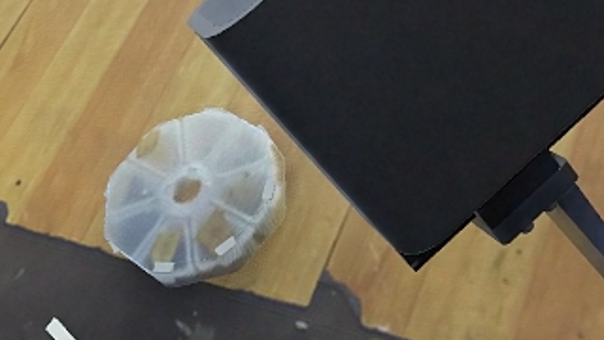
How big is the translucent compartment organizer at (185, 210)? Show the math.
True size ≈ 9.8 cm
Edges: (138, 265), (260, 124)
Size in the image = √((260 − 138)² + (265 − 124)²) = 186 px
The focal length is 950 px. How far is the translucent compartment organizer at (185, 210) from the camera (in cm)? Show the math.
Distance from the camera = focal length × true size / size in the image = 950 × 9.8 / 186 = 50.1 cm
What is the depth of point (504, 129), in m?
0.223
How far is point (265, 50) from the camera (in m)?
0.201
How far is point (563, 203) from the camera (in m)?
0.243
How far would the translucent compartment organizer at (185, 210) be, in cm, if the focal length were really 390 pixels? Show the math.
Distance from the camera = focal length × true size / size in the image = 390 × 9.8 / 186 = 20.5 cm
